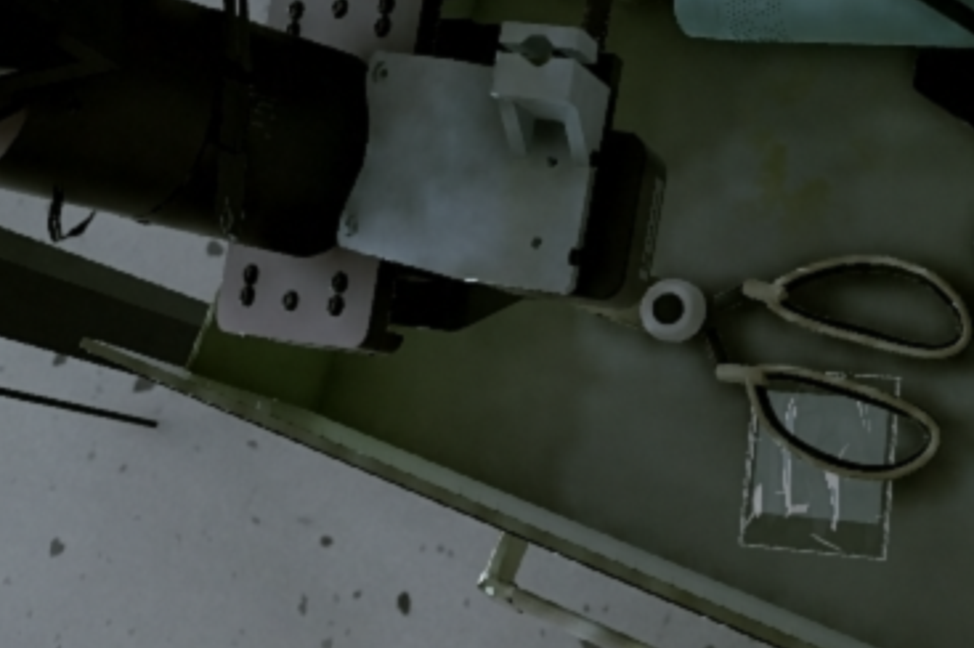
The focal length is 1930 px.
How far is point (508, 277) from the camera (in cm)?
46.5
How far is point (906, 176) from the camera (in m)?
0.702
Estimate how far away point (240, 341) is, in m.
0.714
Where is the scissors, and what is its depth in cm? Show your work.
Location: (757, 399)
Edges: (796, 456), (827, 374)
Size in pixels = sqrt((827 - 796)^2 + (456 - 374)^2) = 88 px
Real size ≈ 3.1 cm
Depth = focal length * real size / size in pixels = 1930 * 3.1 / 88 = 68.0 cm
